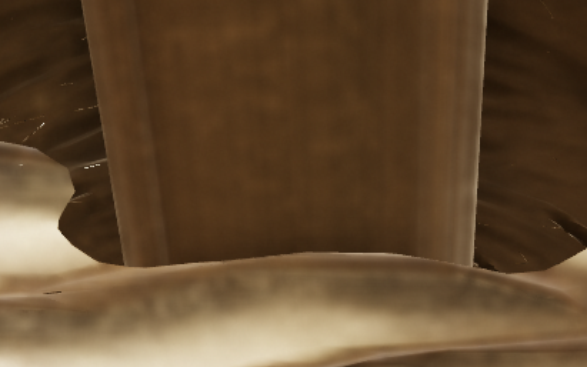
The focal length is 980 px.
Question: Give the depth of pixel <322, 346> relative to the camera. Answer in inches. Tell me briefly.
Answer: 0.7 inches from the camera.

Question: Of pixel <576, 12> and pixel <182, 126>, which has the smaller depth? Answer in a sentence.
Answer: That's pixel <182, 126>.

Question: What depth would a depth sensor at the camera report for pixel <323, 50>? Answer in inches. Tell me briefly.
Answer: About 1.6 inches from the camera.

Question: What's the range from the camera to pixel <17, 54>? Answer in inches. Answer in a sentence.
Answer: It's about 3.2 inches away.

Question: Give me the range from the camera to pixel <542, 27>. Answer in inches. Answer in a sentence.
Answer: The depth is 3.3 inches.

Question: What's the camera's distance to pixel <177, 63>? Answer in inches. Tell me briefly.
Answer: 1.7 inches from the camera.

